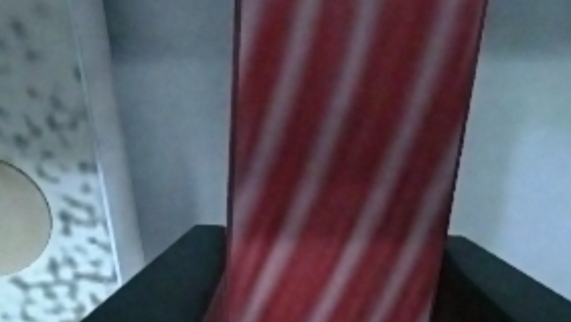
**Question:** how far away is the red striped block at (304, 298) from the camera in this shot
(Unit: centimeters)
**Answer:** Around 10 centimeters.

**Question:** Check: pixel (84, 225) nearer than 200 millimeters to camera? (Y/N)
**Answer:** Y.

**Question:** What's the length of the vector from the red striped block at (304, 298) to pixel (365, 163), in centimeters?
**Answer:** Around 2 centimeters.

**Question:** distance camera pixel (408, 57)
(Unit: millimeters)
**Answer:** Around 90 millimeters.

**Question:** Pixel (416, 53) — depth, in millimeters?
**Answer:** Around 89 millimeters.

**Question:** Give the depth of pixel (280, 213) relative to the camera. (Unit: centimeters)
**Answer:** Around 10 centimeters.

